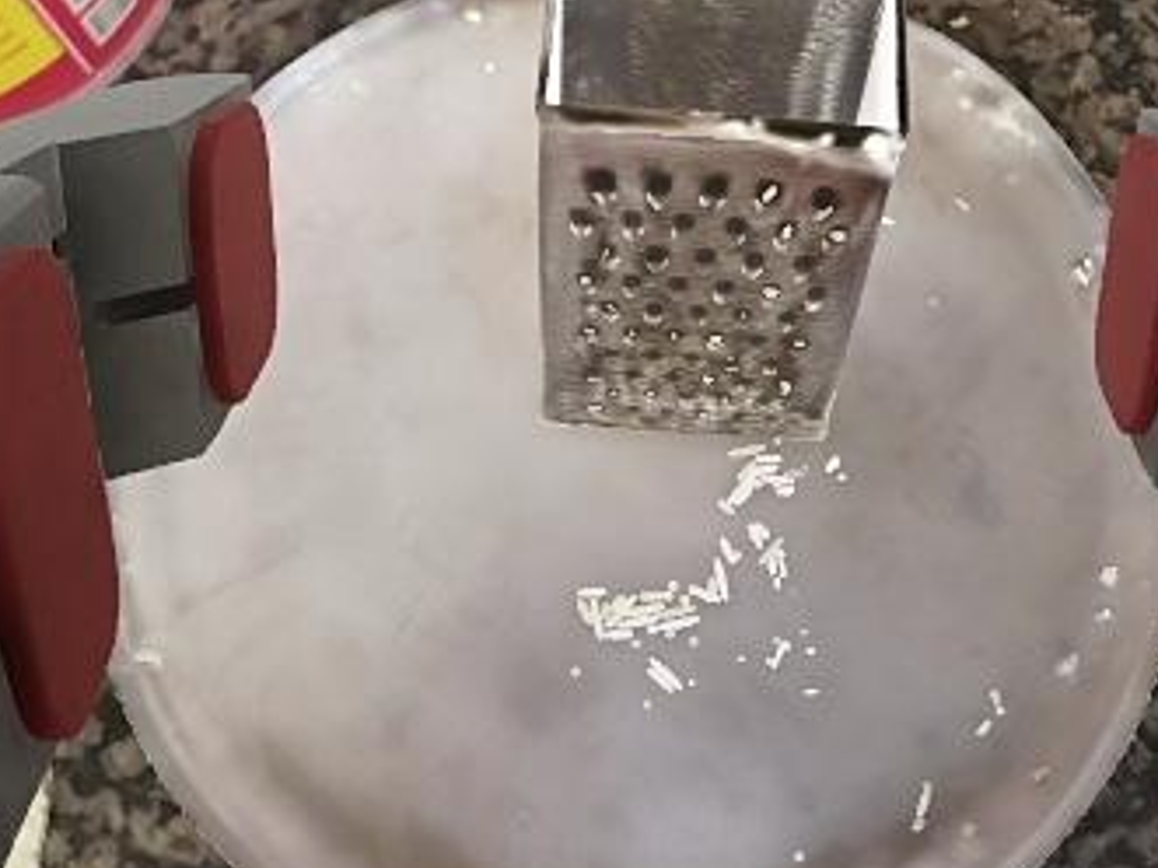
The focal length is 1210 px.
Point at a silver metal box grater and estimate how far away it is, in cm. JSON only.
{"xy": [697, 281], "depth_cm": 26.5}
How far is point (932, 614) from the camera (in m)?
0.36
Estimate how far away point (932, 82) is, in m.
0.38
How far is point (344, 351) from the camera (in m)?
0.38
